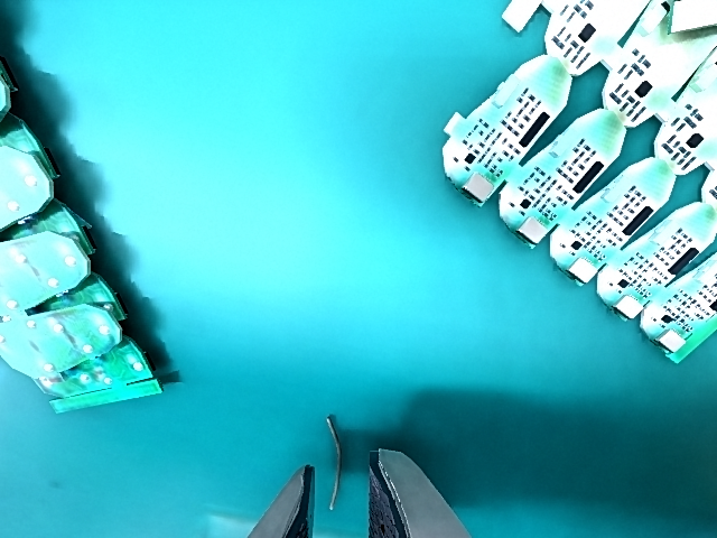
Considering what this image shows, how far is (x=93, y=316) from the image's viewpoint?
0.220 feet

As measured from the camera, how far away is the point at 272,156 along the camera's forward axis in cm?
6.6

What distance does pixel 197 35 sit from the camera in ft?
0.19

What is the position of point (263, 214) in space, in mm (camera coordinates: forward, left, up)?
(69, 28, 16)

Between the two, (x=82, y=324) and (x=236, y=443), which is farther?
(x=236, y=443)

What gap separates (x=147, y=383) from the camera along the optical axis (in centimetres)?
7.7

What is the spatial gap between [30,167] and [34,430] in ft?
0.33

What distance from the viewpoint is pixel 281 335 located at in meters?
0.08

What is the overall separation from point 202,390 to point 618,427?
15.5cm

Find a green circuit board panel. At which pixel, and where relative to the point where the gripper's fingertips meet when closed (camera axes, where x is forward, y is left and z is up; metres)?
[74,326], offset (-0.017, 0.077, 0.054)

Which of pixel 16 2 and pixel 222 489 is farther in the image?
pixel 222 489

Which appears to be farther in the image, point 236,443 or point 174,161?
point 236,443

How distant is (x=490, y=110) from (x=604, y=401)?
4.27 inches

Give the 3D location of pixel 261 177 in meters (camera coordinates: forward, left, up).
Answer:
(0.067, 0.028, 0.026)

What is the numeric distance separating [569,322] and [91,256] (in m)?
0.15

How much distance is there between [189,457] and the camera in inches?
3.57

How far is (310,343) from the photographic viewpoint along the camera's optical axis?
0.260ft

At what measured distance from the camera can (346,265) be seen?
0.240 ft
